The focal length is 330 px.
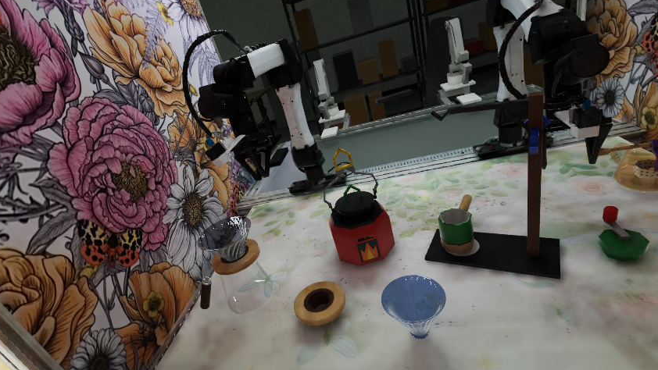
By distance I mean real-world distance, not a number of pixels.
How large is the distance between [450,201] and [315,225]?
1.194 ft

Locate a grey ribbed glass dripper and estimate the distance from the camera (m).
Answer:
(228, 247), 0.597 m

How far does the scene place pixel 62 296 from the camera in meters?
0.53

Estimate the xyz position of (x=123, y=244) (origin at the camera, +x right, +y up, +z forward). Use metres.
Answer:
(-0.440, -0.128, 0.673)

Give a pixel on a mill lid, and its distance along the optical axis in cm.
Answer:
[624,242], 56.6 cm

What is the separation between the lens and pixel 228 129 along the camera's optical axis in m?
1.25

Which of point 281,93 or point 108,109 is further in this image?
point 281,93

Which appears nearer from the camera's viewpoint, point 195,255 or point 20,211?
point 20,211

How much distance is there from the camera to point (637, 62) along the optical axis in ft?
3.03

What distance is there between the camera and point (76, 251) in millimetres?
573

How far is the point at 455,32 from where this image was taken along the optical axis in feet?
5.05

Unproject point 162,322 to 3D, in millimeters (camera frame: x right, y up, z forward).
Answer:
(-391, -323, 735)

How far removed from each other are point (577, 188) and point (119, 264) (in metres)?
1.02

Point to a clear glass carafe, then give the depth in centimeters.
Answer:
(241, 294), 64.8 centimeters

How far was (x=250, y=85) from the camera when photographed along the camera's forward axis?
29.95 inches

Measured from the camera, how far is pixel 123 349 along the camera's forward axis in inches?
24.60

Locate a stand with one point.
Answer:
[531, 250]

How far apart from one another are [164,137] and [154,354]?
1.770 feet

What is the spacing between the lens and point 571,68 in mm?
587

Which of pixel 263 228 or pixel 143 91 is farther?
pixel 263 228

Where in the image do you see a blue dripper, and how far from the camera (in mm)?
(416, 307), 544 mm

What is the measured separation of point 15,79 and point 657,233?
3.740ft
